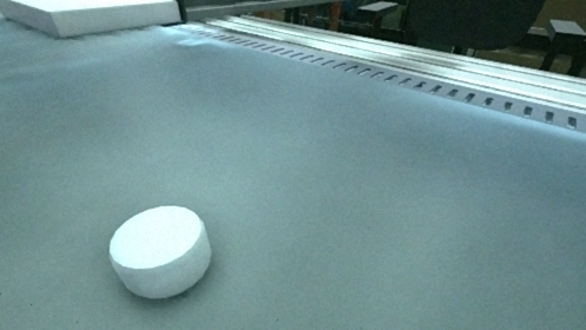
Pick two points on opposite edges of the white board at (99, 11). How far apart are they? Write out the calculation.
True span ≈ 18.0 cm
Opposite edges: (4, 16), (177, 8)
Span in the image = √((177 − 4)² + (16 − 8)²) = 173 px
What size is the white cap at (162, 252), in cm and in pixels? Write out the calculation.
True span ≈ 2.3 cm
Opposite edges: (142, 212), (182, 292)
Span in the image = √((182 − 142)² + (292 − 212)²) = 89 px
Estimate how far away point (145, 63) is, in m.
0.218
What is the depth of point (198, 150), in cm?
12.7
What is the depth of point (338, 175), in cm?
11.6
